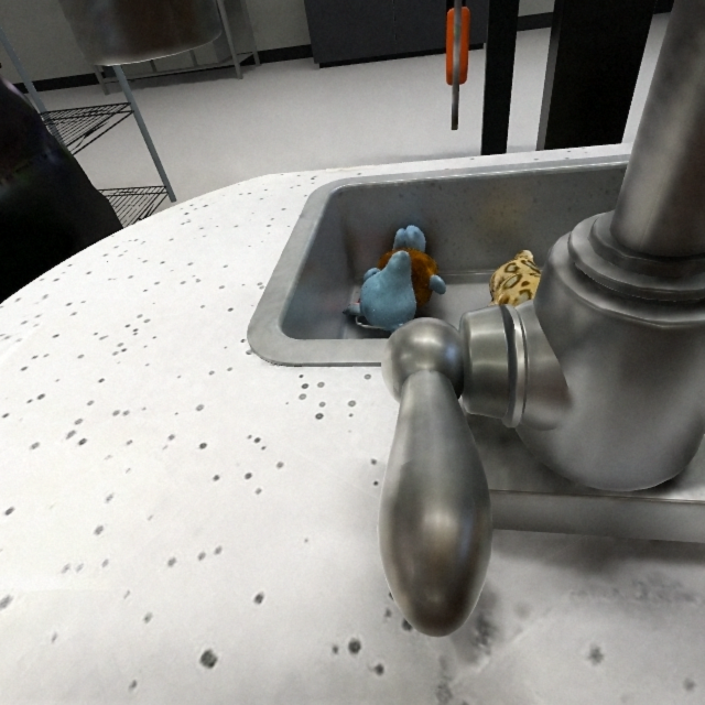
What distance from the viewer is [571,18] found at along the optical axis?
41.0cm

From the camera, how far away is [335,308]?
0.967 ft

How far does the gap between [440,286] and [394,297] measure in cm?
3.6

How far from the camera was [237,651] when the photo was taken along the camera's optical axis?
11.3 centimetres

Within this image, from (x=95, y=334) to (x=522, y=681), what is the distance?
22.2 cm

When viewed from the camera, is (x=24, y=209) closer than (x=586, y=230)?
No

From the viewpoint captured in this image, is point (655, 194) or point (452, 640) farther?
point (452, 640)

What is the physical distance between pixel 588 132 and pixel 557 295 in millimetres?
481

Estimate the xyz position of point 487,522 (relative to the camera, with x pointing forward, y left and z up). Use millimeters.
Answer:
(72, -22, -27)

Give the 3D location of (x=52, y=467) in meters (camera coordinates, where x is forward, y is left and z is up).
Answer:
(0.165, 0.109, -0.042)

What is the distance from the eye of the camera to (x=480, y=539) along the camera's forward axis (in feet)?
0.228

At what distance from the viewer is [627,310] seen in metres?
0.084

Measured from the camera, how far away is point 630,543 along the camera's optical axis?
0.119 metres

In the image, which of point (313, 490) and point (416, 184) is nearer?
point (313, 490)

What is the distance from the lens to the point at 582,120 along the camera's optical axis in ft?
1.525

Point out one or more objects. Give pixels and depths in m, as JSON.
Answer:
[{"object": "plush toy", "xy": [398, 283], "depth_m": 0.272}, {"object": "tap lever", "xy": [429, 541], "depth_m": 0.067}]

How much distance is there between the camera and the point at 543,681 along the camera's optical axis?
0.101 metres

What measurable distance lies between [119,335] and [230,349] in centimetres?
6.3
